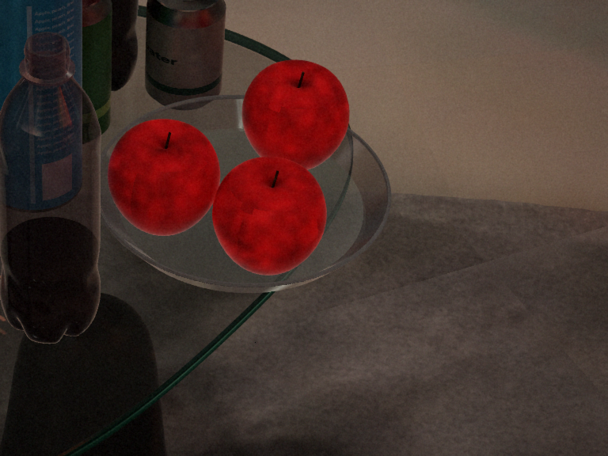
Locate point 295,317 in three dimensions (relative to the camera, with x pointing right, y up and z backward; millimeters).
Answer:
(-8, -84, -1945)

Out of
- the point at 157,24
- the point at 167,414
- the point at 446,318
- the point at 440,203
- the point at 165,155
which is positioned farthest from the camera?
the point at 440,203

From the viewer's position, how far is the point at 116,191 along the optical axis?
1.392 m

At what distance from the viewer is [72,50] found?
1.369 m

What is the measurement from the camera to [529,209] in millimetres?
2096

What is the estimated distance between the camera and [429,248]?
2.036m

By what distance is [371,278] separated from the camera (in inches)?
78.60

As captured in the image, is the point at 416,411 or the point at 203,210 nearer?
the point at 203,210

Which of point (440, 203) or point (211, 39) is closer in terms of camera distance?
point (211, 39)

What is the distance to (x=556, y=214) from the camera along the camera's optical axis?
209.2 centimetres

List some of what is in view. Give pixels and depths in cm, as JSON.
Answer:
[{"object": "red apple", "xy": [287, 212], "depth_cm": 135.3}, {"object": "clear bottle", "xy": [39, 161], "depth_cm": 123.3}]

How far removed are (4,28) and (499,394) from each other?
71.8 cm

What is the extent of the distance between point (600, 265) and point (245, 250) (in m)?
0.750

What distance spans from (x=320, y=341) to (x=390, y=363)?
0.227 ft

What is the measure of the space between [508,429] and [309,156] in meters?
0.495

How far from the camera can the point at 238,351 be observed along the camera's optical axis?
1904 millimetres

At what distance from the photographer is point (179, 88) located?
151.8cm

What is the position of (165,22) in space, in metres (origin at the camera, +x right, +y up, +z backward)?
(-0.099, 0.147, -1.486)
